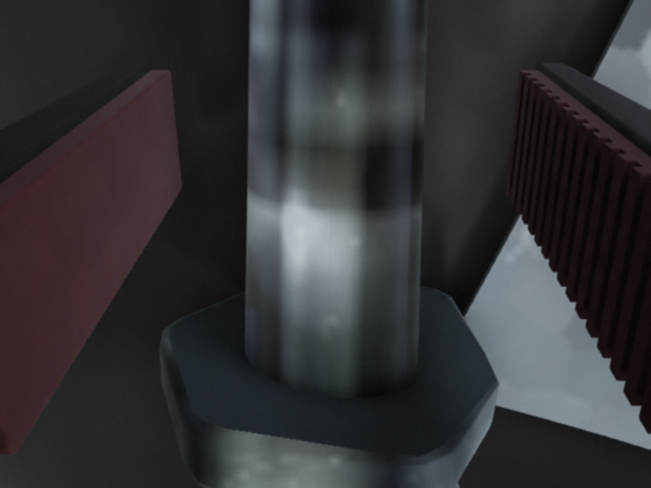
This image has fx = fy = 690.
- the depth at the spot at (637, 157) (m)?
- 0.071 m.
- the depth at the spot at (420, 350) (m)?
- 0.132 m.
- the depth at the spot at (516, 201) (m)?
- 0.115 m.
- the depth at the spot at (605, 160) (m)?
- 0.075 m.
